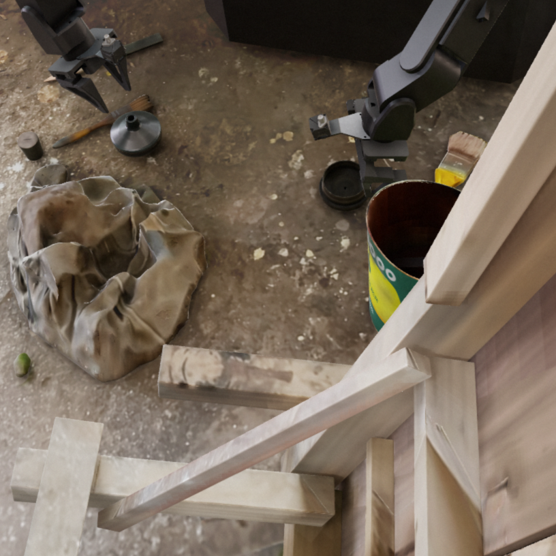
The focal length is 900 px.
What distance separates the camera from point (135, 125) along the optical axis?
56.65 inches

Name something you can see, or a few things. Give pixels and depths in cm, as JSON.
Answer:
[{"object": "grey brown rag", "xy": [137, 281], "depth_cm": 131.2}, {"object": "small brush", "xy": [142, 101], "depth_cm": 152.6}, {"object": "small dark round plug", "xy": [34, 148], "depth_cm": 147.1}]

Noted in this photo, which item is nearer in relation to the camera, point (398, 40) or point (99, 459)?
point (99, 459)

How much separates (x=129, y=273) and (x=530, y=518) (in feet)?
2.651

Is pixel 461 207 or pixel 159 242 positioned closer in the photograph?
pixel 461 207

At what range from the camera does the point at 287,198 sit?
4.679 feet

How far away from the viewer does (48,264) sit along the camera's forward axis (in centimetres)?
127.6

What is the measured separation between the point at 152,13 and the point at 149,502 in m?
0.974

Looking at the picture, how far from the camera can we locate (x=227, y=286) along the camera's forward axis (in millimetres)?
1360

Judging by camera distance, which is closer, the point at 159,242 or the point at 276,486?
the point at 276,486

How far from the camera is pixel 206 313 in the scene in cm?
134.1

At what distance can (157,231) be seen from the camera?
1.314 meters

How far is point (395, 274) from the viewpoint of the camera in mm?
1129

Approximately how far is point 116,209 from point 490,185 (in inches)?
36.35

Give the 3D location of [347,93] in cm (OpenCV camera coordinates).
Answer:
(11.8, -31.3, 151.8)

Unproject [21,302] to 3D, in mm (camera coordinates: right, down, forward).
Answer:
(-382, 36, 1354)

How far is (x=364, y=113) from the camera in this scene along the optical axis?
1.241 m

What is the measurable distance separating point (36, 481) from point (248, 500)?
0.794ft
